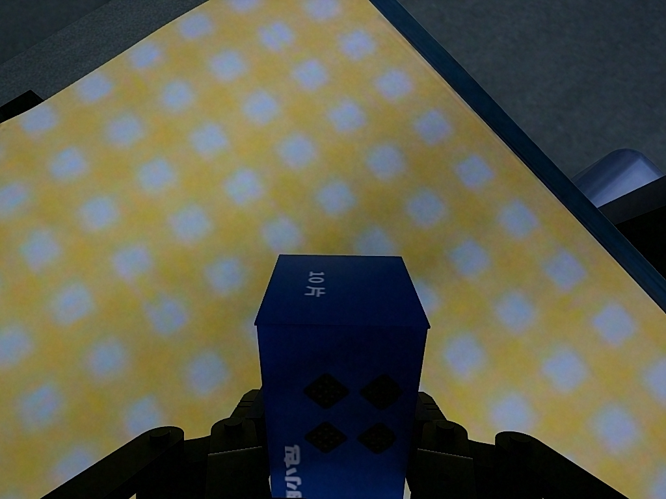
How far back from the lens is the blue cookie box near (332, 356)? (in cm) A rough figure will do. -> 10 centimetres
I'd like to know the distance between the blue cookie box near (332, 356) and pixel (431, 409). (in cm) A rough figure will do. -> 5 centimetres
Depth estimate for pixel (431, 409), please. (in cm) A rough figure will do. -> 13 centimetres
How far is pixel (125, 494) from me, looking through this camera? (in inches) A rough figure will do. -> 3 inches
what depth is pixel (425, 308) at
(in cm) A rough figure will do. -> 30 centimetres
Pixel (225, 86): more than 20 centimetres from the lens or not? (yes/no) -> yes
